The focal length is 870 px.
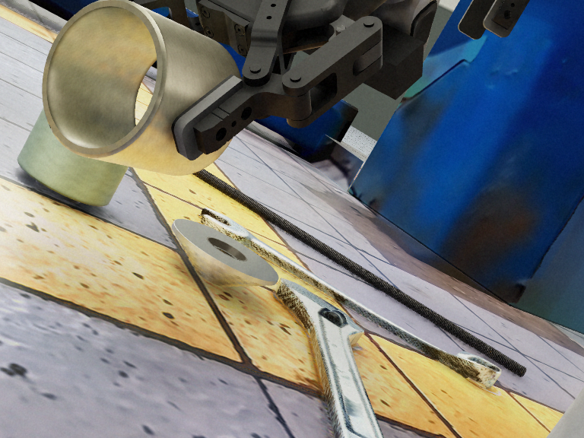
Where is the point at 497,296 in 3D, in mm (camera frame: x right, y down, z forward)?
(298, 113, 1262)

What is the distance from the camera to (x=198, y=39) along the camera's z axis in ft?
1.28

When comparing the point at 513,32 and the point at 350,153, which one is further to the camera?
the point at 350,153

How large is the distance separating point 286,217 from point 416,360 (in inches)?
12.33

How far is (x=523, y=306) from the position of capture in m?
1.26

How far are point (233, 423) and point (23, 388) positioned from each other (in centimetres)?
9.8

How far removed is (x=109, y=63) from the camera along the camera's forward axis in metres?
0.42

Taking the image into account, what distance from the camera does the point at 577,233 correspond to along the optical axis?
4.127 feet

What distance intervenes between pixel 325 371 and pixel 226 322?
0.203 feet

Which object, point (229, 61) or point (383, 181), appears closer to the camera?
point (229, 61)

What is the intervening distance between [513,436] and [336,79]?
317mm

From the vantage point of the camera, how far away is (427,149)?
1414 mm

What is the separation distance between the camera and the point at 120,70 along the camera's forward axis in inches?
16.70

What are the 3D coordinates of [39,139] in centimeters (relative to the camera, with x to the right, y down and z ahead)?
(-15.0, -4.7, 52.2)

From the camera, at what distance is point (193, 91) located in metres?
0.37

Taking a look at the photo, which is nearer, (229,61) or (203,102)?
(203,102)

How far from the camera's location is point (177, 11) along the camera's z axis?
42.8 centimetres
